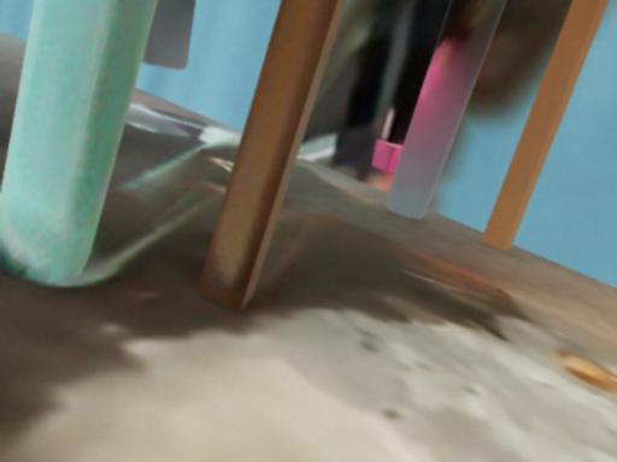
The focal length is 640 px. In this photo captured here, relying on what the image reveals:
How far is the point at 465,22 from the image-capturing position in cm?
55.6

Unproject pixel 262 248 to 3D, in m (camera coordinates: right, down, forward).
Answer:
(-0.022, 0.008, 0.302)

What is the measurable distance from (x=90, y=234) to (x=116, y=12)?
97 millimetres

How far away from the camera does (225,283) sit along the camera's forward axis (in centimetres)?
30.2

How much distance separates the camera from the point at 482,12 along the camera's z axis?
1.811 ft

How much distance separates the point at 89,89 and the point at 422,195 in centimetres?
40.7

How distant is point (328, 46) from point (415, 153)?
324 millimetres

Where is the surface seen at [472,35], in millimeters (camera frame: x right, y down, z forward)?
(144, -172, 558)

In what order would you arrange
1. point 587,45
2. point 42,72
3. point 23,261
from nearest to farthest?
1. point 42,72
2. point 23,261
3. point 587,45

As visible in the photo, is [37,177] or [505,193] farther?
[505,193]

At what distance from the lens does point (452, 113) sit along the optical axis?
581mm

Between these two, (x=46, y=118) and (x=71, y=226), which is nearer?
(x=46, y=118)

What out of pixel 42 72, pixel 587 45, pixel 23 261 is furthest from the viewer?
pixel 587 45

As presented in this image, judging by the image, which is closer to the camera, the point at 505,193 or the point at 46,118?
the point at 46,118

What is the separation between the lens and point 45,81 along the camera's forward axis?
244mm

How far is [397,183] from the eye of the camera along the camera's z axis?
60.9 cm

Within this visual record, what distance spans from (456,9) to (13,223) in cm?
43.4

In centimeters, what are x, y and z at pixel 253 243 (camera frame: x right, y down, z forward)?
(-2.5, 0.6, 29.5)

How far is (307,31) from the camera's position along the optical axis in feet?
0.888

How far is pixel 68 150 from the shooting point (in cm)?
25.4

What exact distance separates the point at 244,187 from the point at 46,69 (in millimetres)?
95

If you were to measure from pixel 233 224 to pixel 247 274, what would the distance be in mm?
25

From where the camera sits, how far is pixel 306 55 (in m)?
0.273
